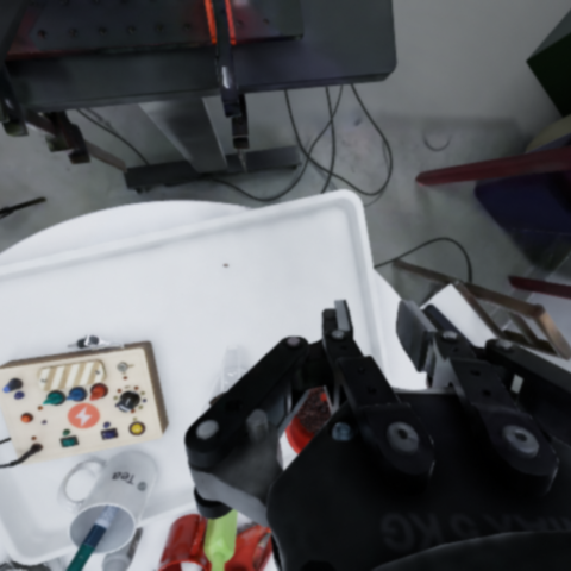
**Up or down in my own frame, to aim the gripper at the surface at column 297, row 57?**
up

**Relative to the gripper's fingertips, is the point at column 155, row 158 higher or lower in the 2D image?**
higher

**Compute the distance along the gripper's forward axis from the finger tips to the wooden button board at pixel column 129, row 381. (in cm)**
18.6 centimeters

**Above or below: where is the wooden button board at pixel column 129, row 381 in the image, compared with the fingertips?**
below

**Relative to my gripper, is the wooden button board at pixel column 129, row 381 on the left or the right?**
left

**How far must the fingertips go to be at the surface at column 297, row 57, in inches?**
12.0 inches

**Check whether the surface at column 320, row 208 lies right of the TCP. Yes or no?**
no

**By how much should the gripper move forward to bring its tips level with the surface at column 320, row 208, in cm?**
31.5 centimeters

